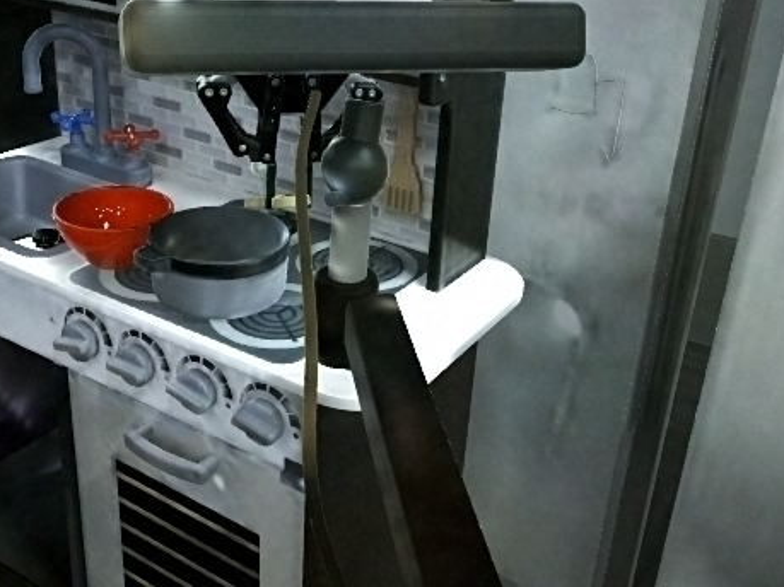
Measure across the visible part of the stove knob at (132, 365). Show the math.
True span: about 3.9 cm
Edges: (118, 351), (148, 381)
Apparent span = sqrt((148 - 118)^2 + (381 - 351)^2) = 42 px
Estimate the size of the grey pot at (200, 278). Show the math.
True span: about 12.7 cm
Edges: (134, 262), (286, 262)
Apparent span = 286 - 134 = 152 px
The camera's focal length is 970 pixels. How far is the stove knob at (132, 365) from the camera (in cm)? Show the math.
Distance from the camera = focal length * true span / apparent span = 970 * 3.9 / 42 = 90.1 cm
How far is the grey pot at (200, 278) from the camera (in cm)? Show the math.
Distance from the camera = focal length * true span / apparent span = 970 * 12.7 / 152 = 81.0 cm
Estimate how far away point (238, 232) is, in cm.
90.5
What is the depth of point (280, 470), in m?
0.816
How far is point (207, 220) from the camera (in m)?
0.898
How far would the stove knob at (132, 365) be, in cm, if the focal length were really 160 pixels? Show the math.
Distance from the camera = focal length * true span / apparent span = 160 * 3.9 / 42 = 14.9 cm
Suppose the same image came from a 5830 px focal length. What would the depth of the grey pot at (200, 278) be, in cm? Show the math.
Distance from the camera = focal length * true span / apparent span = 5830 * 12.7 / 152 = 487.1 cm
